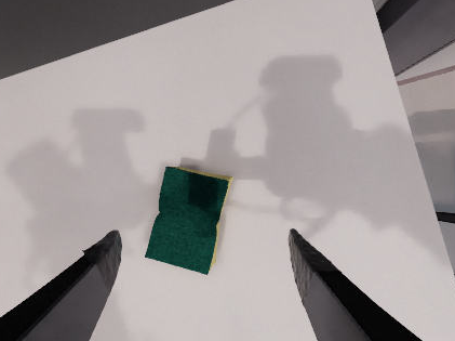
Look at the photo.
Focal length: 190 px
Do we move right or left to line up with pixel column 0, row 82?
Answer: That's left.
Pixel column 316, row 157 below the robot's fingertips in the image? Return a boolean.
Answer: False.
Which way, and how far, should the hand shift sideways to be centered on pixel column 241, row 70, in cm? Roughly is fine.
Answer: For pixel column 241, row 70: 3 centimeters right.
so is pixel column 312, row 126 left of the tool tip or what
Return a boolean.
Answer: false
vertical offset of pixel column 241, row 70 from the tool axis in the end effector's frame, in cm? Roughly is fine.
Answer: Go 8 centimeters up.
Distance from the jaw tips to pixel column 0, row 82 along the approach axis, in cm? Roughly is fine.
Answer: Approx. 20 centimeters.
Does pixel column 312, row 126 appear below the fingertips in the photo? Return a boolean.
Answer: False.
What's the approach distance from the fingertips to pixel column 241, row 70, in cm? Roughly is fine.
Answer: About 18 centimeters.
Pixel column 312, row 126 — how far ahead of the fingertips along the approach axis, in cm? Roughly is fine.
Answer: Something like 14 centimeters.
